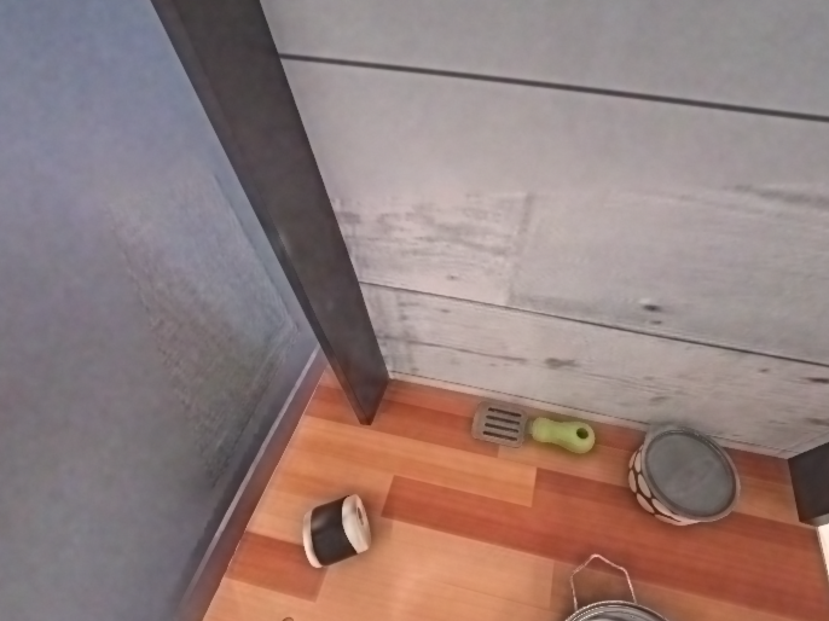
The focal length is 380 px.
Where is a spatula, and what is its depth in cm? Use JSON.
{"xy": [567, 437], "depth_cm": 28.5}
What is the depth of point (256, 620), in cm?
24.1
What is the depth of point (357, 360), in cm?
25.6
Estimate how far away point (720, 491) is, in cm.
25.5
